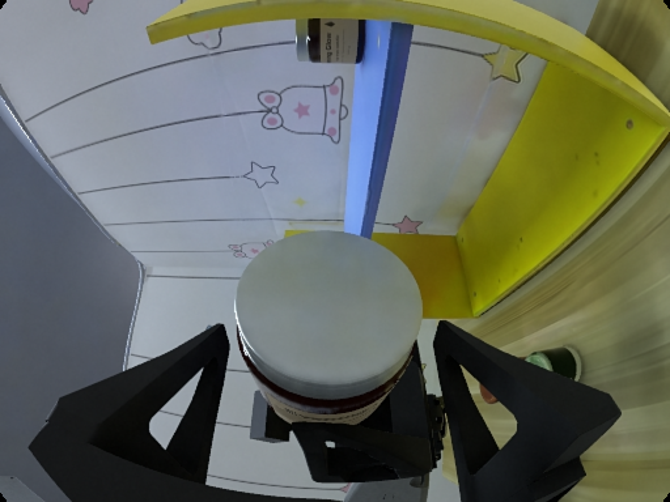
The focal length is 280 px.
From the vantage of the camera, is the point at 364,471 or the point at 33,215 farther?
the point at 33,215

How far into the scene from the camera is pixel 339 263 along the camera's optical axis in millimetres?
92

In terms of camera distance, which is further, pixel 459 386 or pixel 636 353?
pixel 636 353

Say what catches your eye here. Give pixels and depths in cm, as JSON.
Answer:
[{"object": "candle jar", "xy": [338, 412], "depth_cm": 7.7}]

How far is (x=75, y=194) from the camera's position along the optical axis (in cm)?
53.4

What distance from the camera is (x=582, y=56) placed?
0.328 ft

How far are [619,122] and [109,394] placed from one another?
406 mm

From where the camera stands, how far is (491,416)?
433 millimetres

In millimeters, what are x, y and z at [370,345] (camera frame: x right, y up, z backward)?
(9, -25, -72)

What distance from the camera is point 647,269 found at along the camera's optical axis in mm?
163

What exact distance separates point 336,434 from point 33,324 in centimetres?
181.5

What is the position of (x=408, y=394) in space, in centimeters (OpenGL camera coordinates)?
(4.3, -8.4, -14.8)

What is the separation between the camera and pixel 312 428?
0.087 m

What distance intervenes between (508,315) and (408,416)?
1.315ft

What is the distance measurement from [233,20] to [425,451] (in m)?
0.243

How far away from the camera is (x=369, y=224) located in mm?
284

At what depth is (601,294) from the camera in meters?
0.230

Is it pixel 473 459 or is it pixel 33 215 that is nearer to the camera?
pixel 473 459
